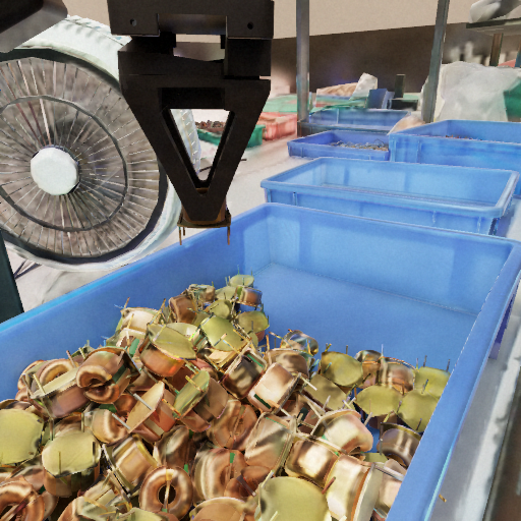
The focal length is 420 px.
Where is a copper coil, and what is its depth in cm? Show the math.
Position in the image: (195, 411)
Edges: (173, 416), (211, 378)
Apparent size = √((211 − 173)² + (416 − 378)²) = 54 px
Real size ≈ 2.7 cm
Distance = focal length × real size ÷ apparent size = 420 × 2.7 ÷ 54 = 21.0 cm
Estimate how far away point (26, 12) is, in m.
0.18
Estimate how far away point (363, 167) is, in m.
0.83
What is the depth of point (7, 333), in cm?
29.1
